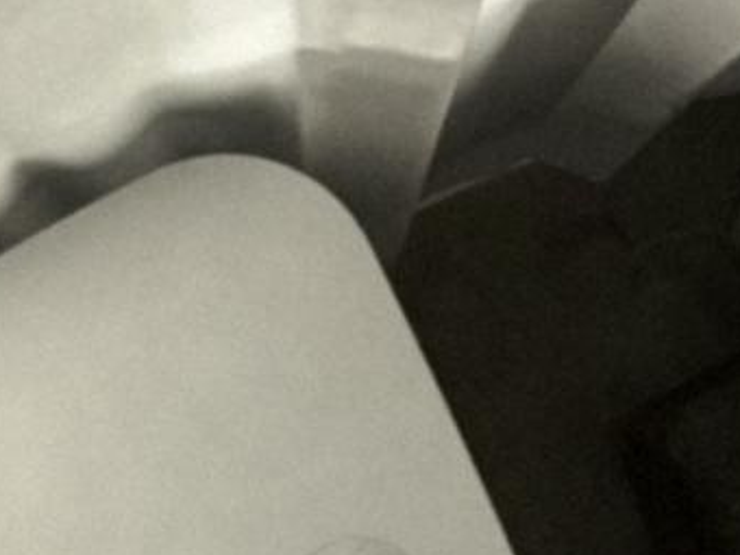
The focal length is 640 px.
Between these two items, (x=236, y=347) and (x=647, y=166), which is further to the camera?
(x=647, y=166)

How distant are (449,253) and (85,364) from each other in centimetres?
84.1

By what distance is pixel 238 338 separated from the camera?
0.281m

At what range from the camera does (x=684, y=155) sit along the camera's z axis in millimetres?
1140

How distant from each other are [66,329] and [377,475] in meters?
0.161

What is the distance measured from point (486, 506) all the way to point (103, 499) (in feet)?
0.576

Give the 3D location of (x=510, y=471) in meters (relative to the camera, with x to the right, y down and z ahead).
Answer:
(0.232, 0.310, 0.993)

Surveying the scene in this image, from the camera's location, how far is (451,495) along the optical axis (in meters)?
0.269

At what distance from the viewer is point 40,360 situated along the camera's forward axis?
27.5cm

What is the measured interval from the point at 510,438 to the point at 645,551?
1.072 ft

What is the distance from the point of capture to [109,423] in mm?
270

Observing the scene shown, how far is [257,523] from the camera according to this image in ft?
0.861

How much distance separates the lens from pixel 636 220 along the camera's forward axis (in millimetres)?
1102

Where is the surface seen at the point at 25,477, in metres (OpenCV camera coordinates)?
(-0.164, 0.089, 0.262)

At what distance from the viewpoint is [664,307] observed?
1068 millimetres

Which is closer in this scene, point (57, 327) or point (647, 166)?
point (57, 327)

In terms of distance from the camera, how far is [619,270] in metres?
1.079

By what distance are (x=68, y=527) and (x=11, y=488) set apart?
0.035m

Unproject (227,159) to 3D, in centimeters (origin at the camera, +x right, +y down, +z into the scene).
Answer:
(-6.7, -5.8, 30.0)

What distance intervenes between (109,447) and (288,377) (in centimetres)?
8.9
